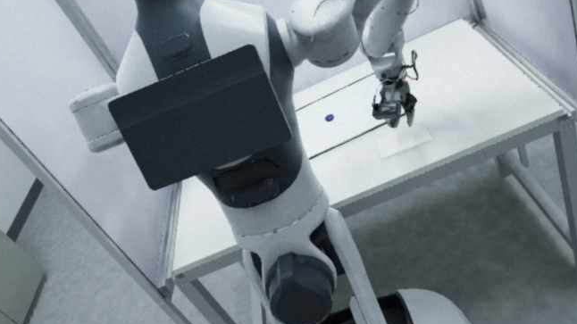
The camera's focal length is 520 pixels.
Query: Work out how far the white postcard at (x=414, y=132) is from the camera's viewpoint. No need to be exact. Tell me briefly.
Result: 1.5 m or so.
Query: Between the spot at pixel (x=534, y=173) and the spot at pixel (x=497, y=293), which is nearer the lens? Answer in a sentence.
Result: The spot at pixel (x=497, y=293) is closest.
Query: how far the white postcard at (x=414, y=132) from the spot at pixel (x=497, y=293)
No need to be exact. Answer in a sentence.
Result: The distance is about 0.7 m.
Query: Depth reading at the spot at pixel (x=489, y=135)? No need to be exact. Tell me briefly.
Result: 1.3 m or so.
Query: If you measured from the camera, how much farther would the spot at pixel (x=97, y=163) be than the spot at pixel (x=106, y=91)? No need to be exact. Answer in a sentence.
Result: The gap is 0.4 m.
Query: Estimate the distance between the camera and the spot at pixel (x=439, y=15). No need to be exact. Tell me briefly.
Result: About 1.8 m.
